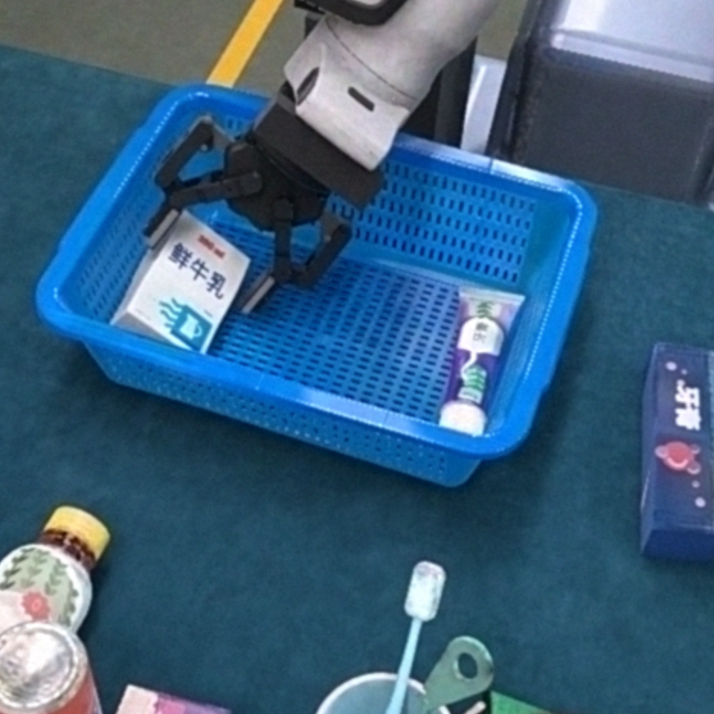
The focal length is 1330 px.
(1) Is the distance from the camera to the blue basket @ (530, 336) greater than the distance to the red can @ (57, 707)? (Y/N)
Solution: Y
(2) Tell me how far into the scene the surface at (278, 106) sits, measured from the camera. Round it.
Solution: From where the picture was taken, the surface at (278, 106) is about 86 cm away.
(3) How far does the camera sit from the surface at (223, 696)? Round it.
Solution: Looking through the camera, the surface at (223, 696) is about 84 cm away.
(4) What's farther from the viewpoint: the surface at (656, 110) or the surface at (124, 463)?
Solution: Seen from the camera, of the surface at (656, 110) and the surface at (124, 463) the further one is the surface at (656, 110).
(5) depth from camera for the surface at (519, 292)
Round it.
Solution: Looking through the camera, the surface at (519, 292) is about 105 cm away.
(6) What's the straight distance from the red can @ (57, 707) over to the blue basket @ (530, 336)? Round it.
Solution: The segment joining the red can @ (57, 707) and the blue basket @ (530, 336) has a length of 44 cm.
